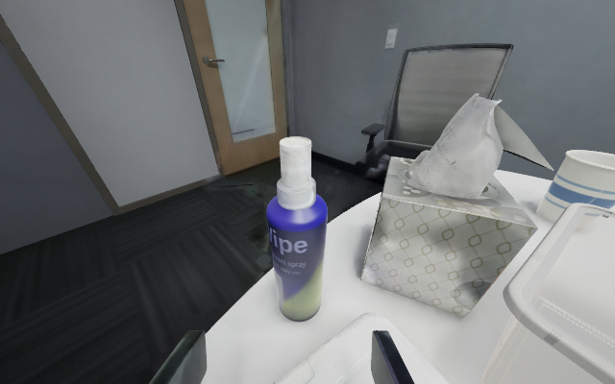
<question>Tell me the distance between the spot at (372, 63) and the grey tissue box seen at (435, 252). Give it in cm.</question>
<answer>181.4 cm</answer>
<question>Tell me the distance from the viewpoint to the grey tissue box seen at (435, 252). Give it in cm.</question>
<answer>19.0 cm</answer>
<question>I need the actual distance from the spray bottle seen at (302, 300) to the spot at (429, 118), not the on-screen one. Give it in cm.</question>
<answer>133.8 cm</answer>
